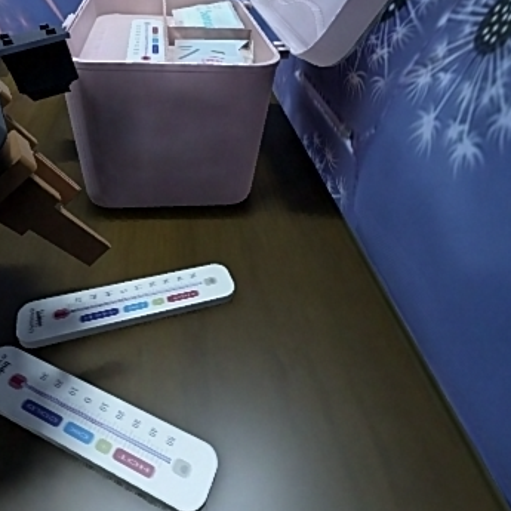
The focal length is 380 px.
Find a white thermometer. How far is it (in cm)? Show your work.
Pixel: (196, 292)
Opposite edges: (16, 329), (230, 277)
Span in pixels = sqrt((230 - 16)^2 + (329 - 277)^2) = 220 px
Physical span ≈ 14.3 cm
Depth = focal length * physical span / span in pixels = 380 * 14.3 / 220 = 24.7 cm
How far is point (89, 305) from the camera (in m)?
0.252
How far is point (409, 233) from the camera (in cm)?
26.0
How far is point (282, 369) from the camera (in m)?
0.236
